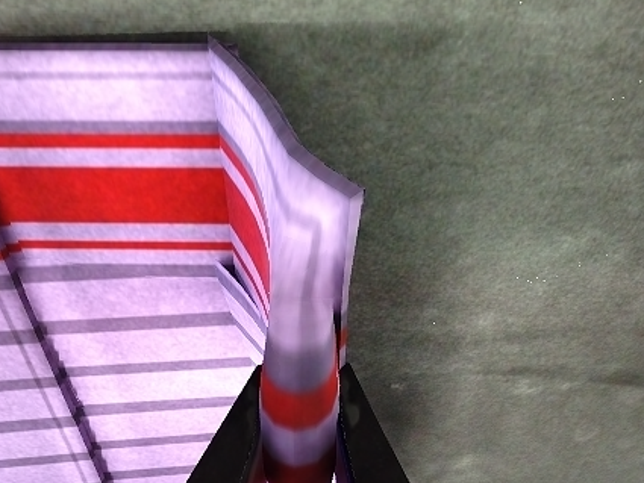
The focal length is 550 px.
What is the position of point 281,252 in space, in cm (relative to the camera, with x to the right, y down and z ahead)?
(-0.7, 0.2, 9.0)

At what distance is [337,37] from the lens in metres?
0.151

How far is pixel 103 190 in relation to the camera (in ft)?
0.534

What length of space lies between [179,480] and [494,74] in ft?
0.768

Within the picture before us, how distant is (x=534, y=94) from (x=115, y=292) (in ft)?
0.498

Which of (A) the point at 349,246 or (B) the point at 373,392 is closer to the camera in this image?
(A) the point at 349,246

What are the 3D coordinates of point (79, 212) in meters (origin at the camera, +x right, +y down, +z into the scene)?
(-0.074, -0.009, 0.168)

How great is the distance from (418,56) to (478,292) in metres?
0.104

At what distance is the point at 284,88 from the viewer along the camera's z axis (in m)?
0.159

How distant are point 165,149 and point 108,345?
92 millimetres

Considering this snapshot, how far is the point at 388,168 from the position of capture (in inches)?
7.11

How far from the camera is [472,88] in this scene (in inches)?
6.53

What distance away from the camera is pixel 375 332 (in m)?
0.230

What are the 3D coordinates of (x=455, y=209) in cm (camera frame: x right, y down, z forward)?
(4.7, -1.1, 19.5)

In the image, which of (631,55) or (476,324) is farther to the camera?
(476,324)

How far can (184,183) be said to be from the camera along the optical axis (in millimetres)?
161

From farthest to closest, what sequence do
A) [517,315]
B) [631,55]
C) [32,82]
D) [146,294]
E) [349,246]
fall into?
[517,315], [146,294], [631,55], [32,82], [349,246]

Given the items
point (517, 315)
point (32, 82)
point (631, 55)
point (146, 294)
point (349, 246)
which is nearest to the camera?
point (349, 246)

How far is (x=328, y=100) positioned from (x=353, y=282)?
0.076 m

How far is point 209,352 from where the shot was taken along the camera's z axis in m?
0.214

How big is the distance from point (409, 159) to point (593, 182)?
0.069 metres

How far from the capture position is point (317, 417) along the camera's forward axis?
8.4 cm

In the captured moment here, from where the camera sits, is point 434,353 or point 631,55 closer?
point 631,55
